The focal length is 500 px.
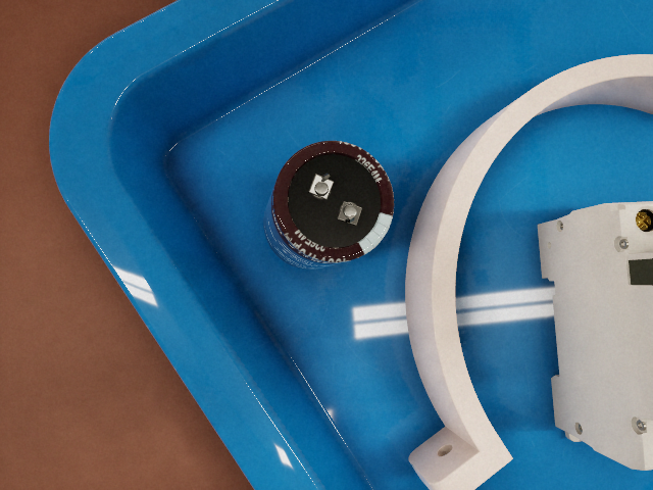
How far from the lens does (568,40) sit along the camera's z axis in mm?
193

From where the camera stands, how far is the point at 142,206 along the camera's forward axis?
0.14 meters

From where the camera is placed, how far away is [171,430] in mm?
165

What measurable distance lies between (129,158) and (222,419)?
0.262 feet

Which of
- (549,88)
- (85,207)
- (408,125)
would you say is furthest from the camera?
(408,125)

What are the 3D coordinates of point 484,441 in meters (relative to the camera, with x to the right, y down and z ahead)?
(0.047, 0.058, 0.148)

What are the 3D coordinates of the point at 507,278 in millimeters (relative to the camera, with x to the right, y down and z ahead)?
(66, 12, 181)

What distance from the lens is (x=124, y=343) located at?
164 mm

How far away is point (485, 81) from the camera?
18.6cm

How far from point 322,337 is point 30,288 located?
97 millimetres

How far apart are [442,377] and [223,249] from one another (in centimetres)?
8.1

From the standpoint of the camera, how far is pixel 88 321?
16.3 cm

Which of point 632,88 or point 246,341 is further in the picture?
point 632,88

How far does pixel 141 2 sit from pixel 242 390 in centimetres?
13.7

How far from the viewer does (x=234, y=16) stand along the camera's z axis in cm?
14.5

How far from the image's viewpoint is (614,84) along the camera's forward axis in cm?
17.0

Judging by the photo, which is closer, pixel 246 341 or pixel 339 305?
pixel 246 341
